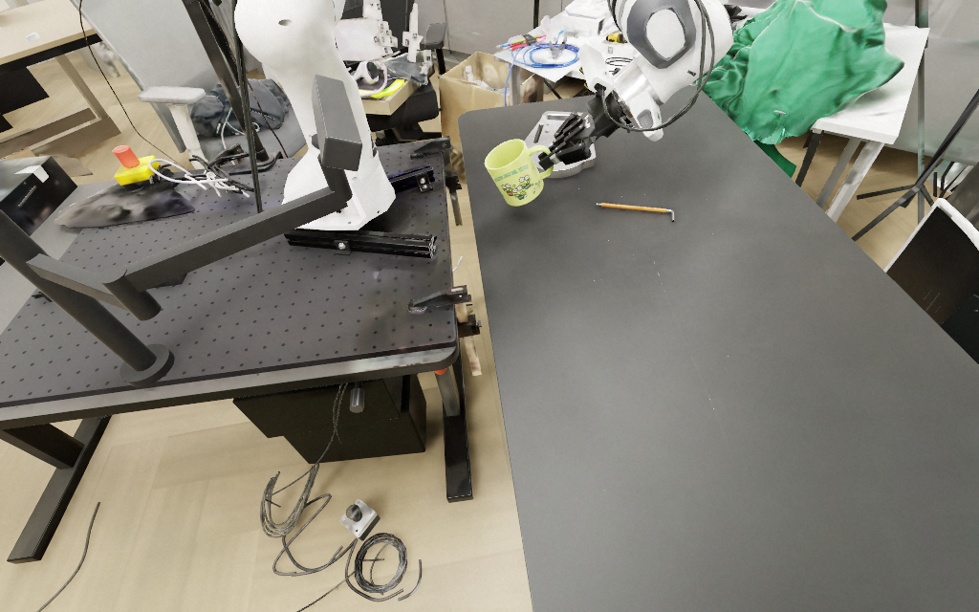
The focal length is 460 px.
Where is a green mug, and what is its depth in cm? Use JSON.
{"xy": [511, 184], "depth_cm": 86.6}
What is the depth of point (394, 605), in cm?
116.8
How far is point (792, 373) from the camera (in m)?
0.675
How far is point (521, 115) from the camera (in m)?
1.263
